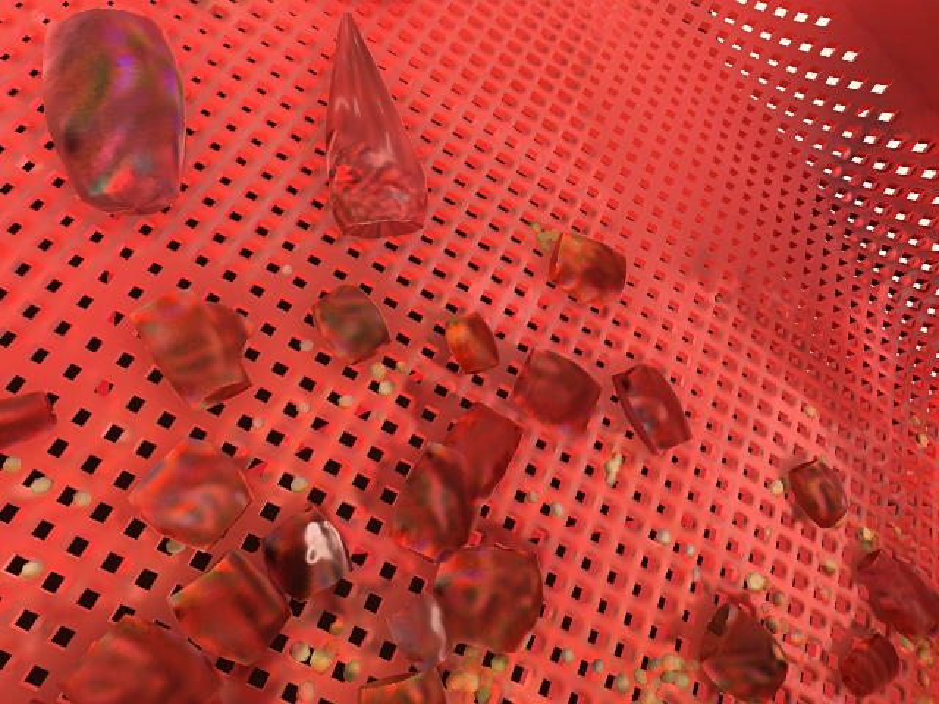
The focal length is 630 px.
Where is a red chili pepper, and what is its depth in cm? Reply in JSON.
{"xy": [361, 206], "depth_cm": 12.7}
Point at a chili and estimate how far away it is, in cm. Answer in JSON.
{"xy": [135, 118], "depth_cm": 11.4}
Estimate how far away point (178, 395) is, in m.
0.110
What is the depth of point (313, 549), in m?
0.105
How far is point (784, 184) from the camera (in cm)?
18.7
